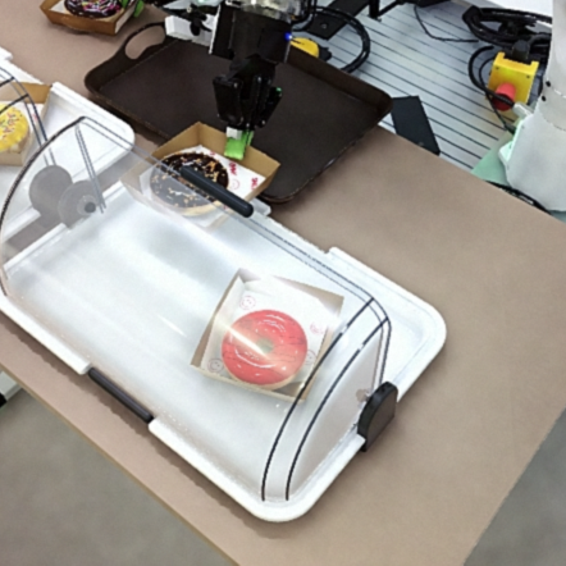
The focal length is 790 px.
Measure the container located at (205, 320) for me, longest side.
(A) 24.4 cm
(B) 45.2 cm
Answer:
(B)
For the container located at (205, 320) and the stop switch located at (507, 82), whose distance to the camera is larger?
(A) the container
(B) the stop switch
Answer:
(B)
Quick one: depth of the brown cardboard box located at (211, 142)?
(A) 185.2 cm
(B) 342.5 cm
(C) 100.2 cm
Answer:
(C)
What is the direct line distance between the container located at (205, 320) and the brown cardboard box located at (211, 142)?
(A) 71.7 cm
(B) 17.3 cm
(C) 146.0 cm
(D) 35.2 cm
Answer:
(D)
